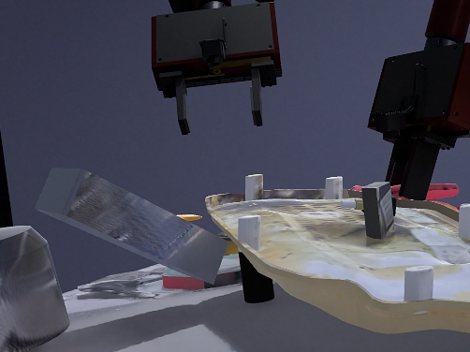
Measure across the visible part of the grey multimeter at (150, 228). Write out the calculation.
Physical size ~ 14.5 cm
Edge pixels: (44, 185), (222, 257)
Size in pixels = sqrt((222 - 44)**2 + (257 - 185)**2) = 192 px
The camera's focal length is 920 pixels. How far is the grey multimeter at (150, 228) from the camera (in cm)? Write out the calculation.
Depth = focal length * physical size / size in pixels = 920 * 14.5 / 192 = 69.5 cm
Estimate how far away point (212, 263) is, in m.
0.695
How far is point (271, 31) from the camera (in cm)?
107.5
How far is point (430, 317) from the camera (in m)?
0.488
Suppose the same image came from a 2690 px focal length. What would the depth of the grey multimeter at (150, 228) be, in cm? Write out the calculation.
Depth = focal length * physical size / size in pixels = 2690 * 14.5 / 192 = 203.2 cm
